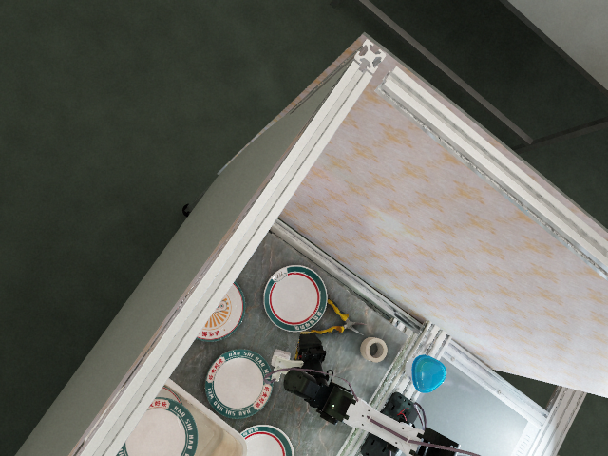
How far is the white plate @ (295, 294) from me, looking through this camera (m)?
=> 1.71 metres
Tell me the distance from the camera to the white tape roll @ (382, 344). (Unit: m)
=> 1.74 metres
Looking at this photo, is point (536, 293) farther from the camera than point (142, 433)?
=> no
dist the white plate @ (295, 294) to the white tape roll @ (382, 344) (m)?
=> 0.28 metres
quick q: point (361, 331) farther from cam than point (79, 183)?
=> no
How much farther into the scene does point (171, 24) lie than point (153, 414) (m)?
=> 1.04 metres
